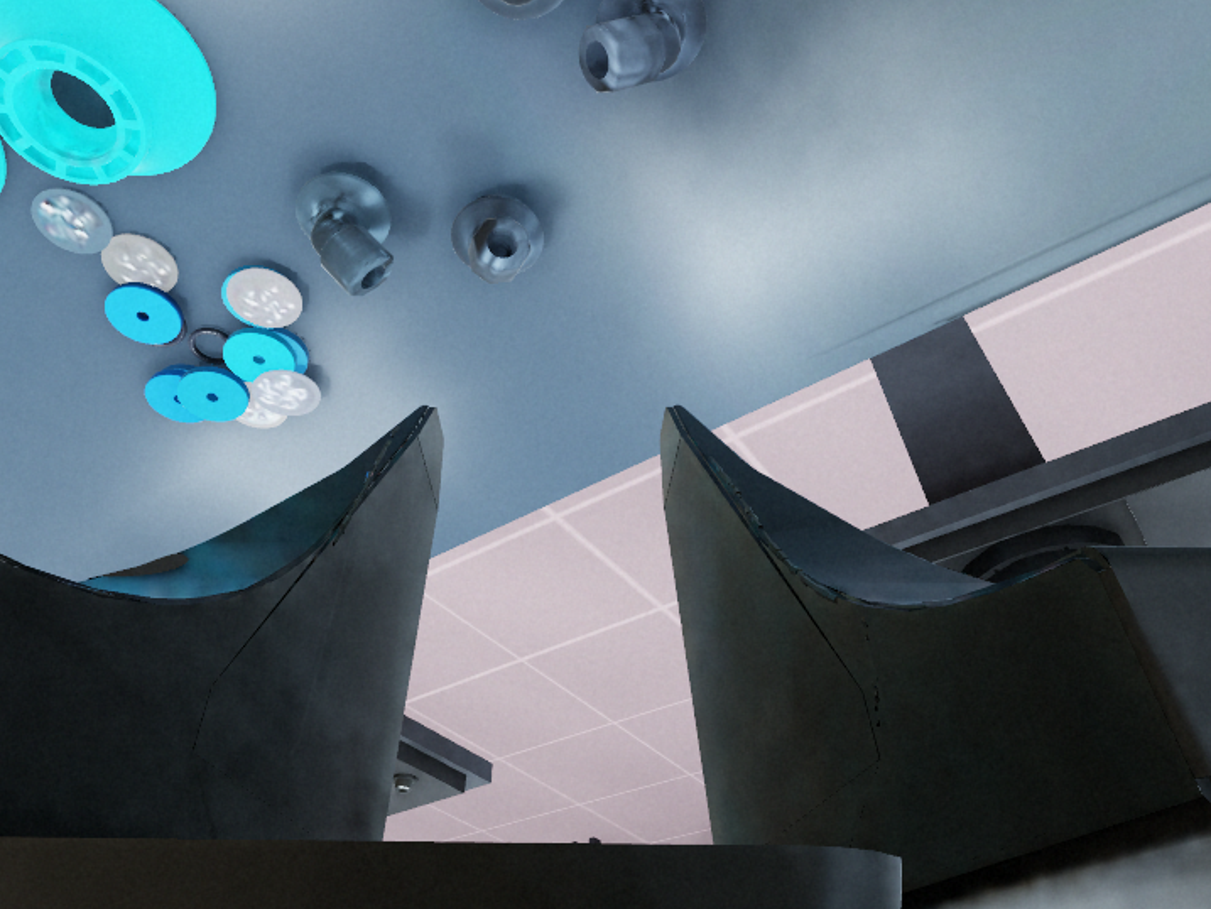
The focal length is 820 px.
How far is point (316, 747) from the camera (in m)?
0.085
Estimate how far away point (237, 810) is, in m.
0.066
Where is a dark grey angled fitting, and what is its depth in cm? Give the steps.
Position in the image: (348, 215)
Edge pixels: (323, 174), (379, 287)
Span in the image = √((379 - 323)² + (287 - 174)²) = 126 px
Real span ≈ 3.9 cm
Depth = focal length × real span / span in the image = 820 × 3.9 / 126 = 25.4 cm
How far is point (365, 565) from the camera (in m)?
0.101
